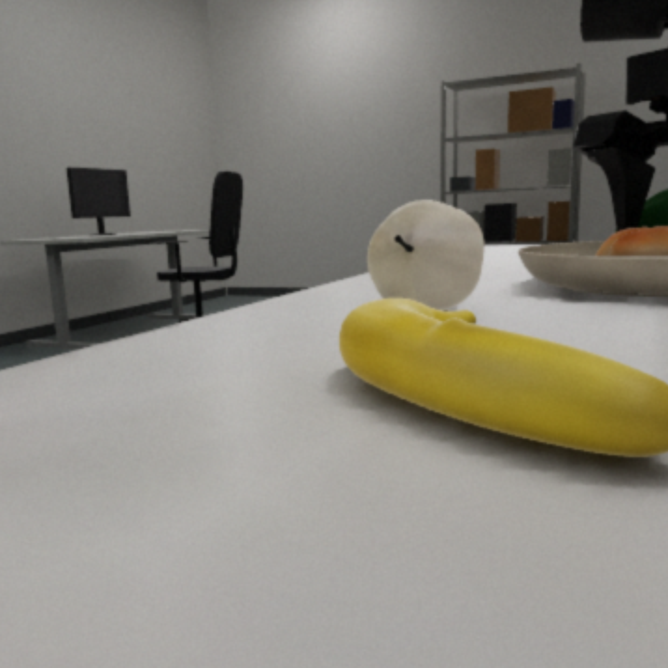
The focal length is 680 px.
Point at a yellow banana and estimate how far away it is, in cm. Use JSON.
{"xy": [417, 340], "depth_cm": 22.4}
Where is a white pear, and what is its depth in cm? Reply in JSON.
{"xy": [435, 273], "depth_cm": 40.5}
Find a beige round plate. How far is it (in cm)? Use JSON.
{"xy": [588, 269], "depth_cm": 48.1}
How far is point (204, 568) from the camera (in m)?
0.14
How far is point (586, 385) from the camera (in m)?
0.17
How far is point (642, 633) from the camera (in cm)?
11.1
